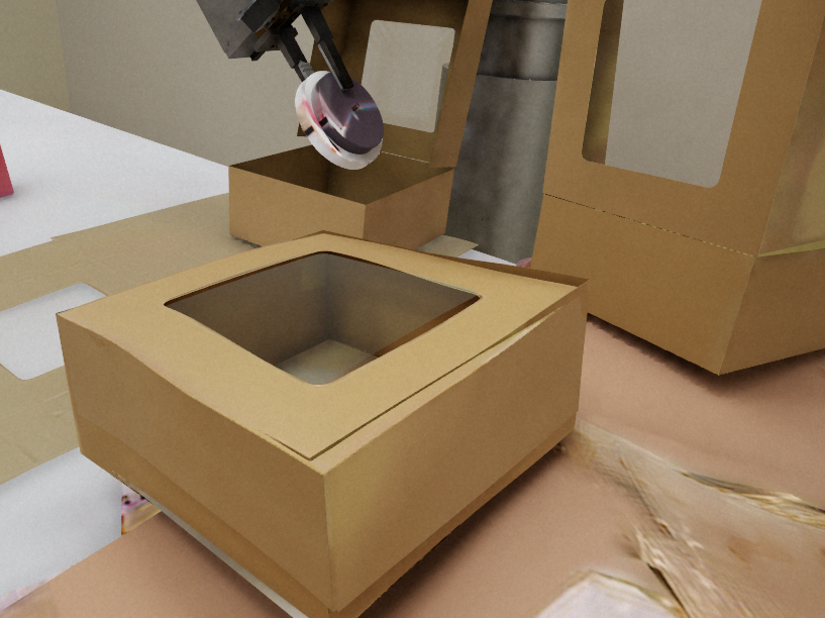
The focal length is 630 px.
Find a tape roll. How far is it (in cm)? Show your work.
Position in the image: (348, 143)
Opposite edges: (303, 81), (377, 155)
Size in the image = √((377 − 303)² + (155 − 81)²) = 105 px
True size ≈ 9.1 cm
Distance = focal length × true size / size in the image = 630 × 9.1 / 105 = 54.6 cm
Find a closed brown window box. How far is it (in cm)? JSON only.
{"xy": [252, 426], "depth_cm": 18.5}
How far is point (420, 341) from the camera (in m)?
0.23
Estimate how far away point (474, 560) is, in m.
0.24
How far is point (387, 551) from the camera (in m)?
0.20
